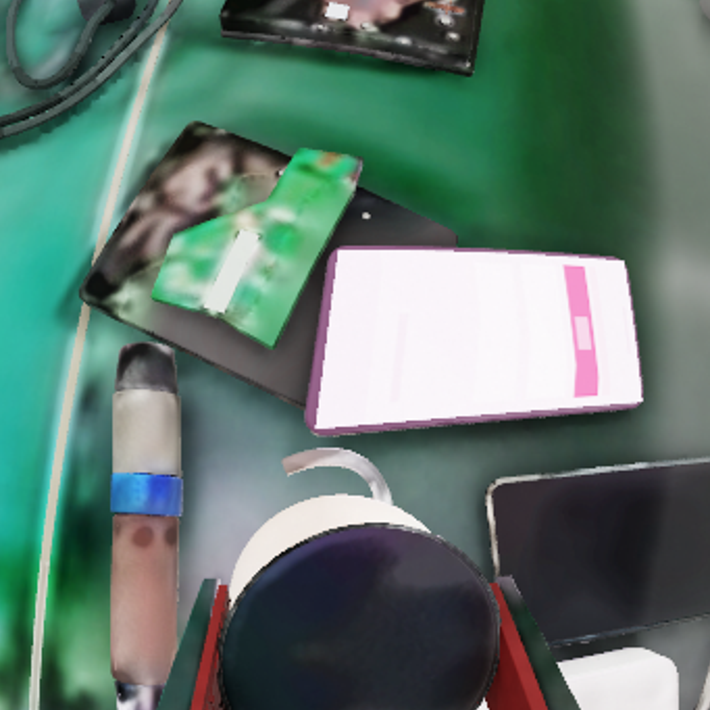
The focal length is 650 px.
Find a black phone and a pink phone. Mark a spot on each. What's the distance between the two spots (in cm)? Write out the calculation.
Black phone: at (694, 523), depth ≈ 27.4 cm
Pink phone: at (523, 313), depth ≈ 27.1 cm
Gap in the image plane ≈ 13.2 cm
Depth gap = 27.4 - 27.1 = 0.3 cm
Straight-line distance = √(gap in the image plane² + depth gap²) = √(13.2² + 0.3²) = 13.2 cm
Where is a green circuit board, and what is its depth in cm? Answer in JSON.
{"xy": [232, 257], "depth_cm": 26.8}
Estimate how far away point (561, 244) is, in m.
0.294
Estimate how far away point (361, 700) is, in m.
0.117
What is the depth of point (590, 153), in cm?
30.0
